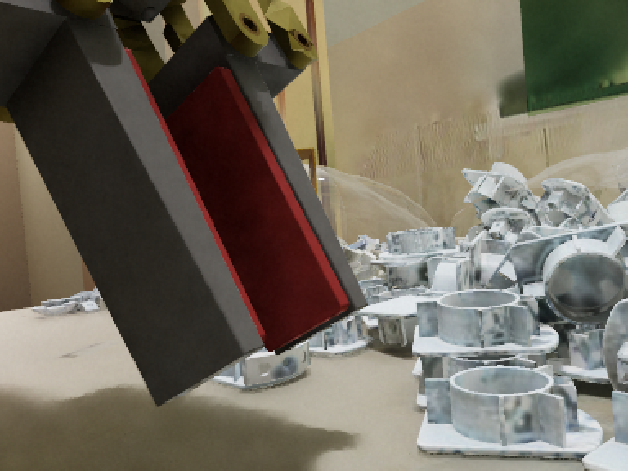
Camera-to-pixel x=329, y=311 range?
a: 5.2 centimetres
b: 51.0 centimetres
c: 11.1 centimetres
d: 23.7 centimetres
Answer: c
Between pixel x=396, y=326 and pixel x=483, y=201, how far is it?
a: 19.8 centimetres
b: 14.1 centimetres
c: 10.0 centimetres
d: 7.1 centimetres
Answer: b
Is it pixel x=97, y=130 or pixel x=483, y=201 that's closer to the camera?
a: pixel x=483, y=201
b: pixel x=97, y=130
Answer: b
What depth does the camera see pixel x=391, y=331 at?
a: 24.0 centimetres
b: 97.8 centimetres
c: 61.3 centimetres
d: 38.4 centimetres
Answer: a
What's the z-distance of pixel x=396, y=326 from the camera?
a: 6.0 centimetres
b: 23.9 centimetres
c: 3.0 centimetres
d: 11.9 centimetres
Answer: b
